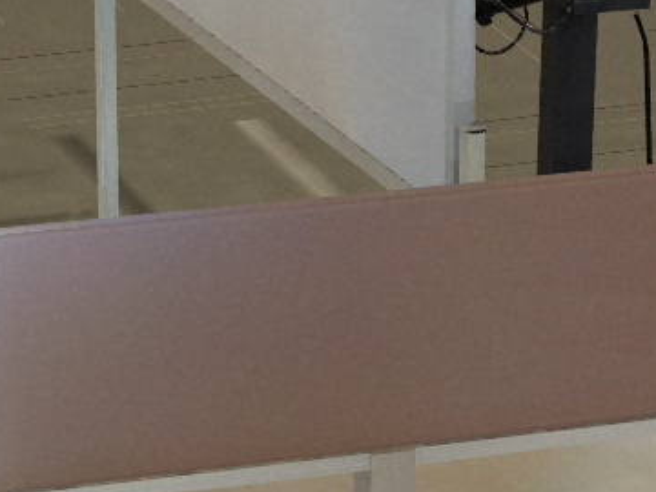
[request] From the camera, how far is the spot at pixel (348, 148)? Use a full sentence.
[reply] The distance from the camera to the spot at pixel (348, 148) is 13.7 ft.
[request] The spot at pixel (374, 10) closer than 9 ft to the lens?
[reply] No
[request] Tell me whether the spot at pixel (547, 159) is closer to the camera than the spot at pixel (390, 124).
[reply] No
